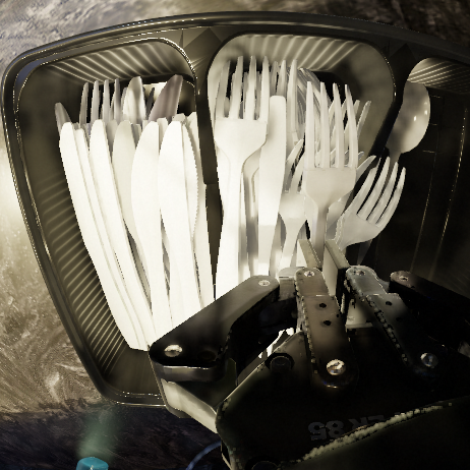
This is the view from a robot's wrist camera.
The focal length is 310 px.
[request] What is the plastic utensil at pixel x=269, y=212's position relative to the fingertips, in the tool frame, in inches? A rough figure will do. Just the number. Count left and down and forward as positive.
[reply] (+1, -1, +0)
